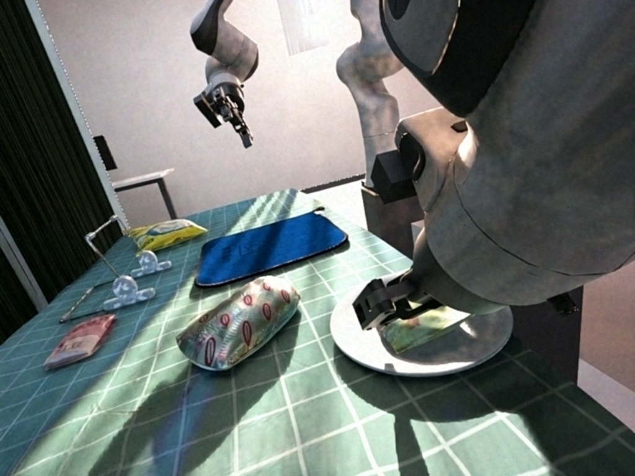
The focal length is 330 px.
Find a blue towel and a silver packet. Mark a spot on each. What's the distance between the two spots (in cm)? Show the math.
Blue towel: at (296, 237), depth ≈ 69.8 cm
Silver packet: at (226, 321), depth ≈ 36.3 cm
Offset across the image ≈ 10.8 cm
Depth offset = 69.8 − 36.3 = 33.5 cm
Straight-line distance = √(offset across the image² + depth offset²) = √(10.8² + 33.5²) = 35.2 cm
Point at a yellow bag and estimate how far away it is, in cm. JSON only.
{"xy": [175, 230], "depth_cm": 85.0}
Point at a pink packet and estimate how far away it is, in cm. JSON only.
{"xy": [82, 336], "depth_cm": 45.4}
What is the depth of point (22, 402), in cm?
37.7
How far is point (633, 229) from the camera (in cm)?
10.6
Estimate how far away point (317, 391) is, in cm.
29.7
